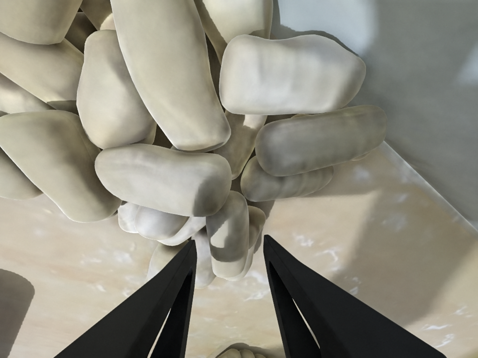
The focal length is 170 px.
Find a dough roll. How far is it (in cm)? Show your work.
Location: (226, 255)
Endpoints: (207, 234), (249, 234)
Size in the image = 249 − 207 = 42 px
Actual size ≈ 2.7 cm
Depth = focal length × actual size / size in the image = 170 × 2.7 / 42 = 10.9 cm
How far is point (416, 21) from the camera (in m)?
0.05
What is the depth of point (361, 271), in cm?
19.1
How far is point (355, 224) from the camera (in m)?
0.16
